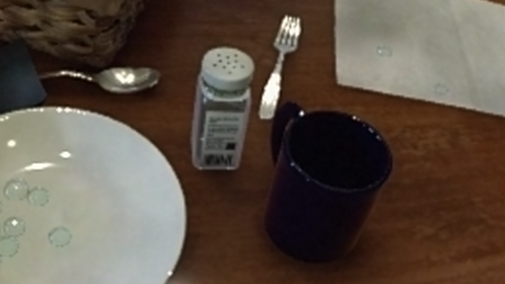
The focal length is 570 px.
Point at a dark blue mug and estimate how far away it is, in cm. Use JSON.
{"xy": [344, 183], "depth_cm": 47.4}
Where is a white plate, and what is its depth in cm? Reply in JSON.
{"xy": [133, 222], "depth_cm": 41.4}
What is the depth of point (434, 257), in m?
0.470
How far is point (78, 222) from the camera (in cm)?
40.6
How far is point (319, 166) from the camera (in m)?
0.472
